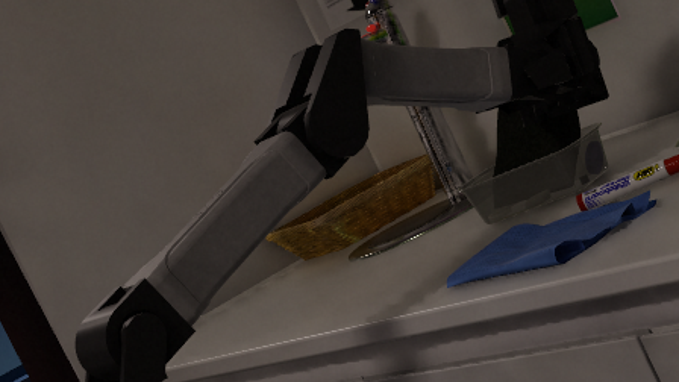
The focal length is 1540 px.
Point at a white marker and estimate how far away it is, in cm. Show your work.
Location: (616, 191)
Edge pixels: (577, 205), (665, 168)
Size in pixels = √((665 - 577)² + (205 - 168)²) = 95 px
Actual size ≈ 9.8 cm
Distance = focal length × actual size / size in pixels = 1540 × 9.8 / 95 = 158.9 cm
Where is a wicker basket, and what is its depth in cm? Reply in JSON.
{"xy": [338, 229], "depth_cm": 218.6}
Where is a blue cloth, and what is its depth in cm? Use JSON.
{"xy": [508, 246], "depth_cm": 150.3}
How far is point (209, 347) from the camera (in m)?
1.879
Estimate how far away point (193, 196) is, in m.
2.226
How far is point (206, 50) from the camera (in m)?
2.295
